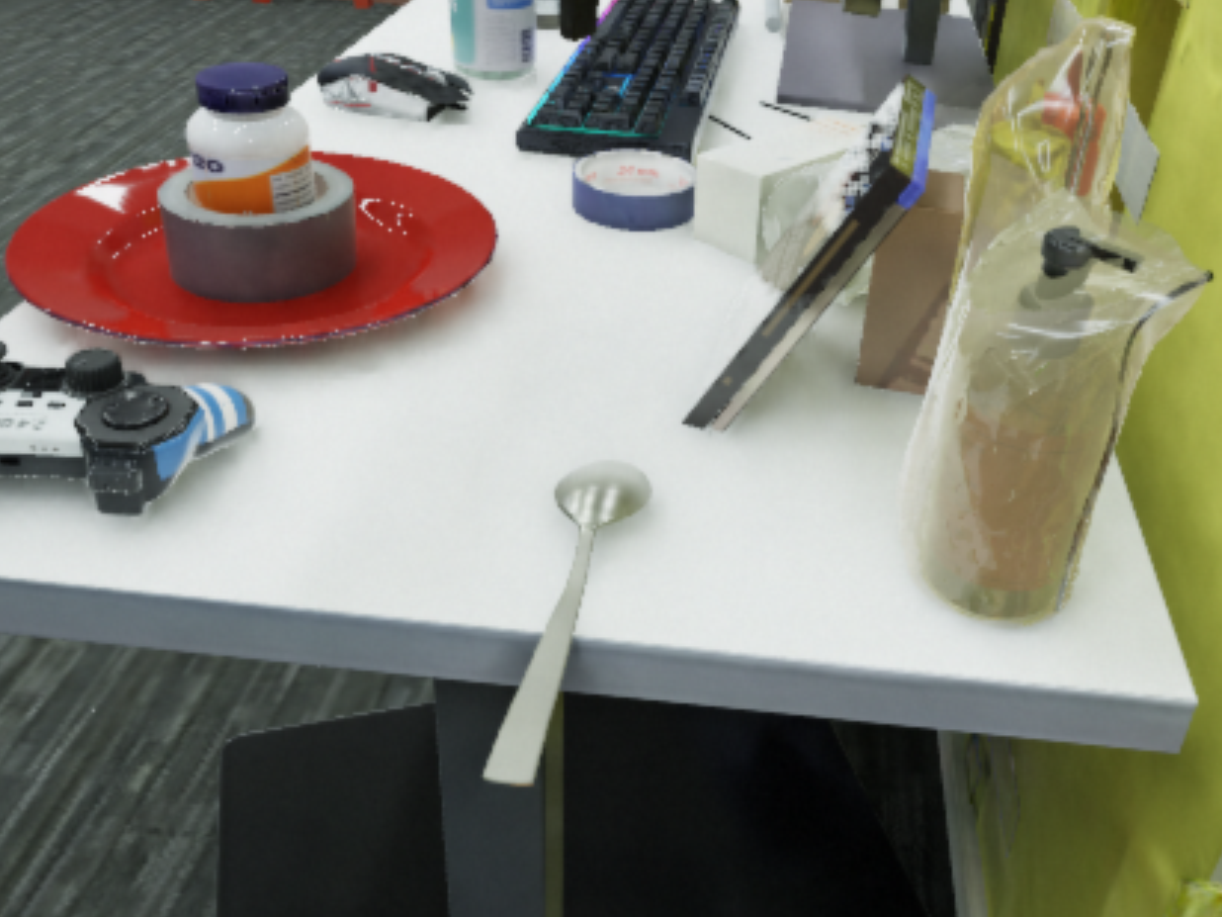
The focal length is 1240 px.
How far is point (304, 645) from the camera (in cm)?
49.5
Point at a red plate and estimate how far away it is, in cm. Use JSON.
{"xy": [90, 280], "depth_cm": 66.9}
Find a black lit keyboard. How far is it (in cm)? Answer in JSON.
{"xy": [651, 108], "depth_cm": 94.1}
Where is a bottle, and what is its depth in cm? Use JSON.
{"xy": [1078, 363], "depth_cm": 44.1}
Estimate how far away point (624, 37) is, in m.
1.107
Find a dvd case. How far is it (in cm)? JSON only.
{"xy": [894, 143], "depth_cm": 56.1}
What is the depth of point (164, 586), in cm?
48.9
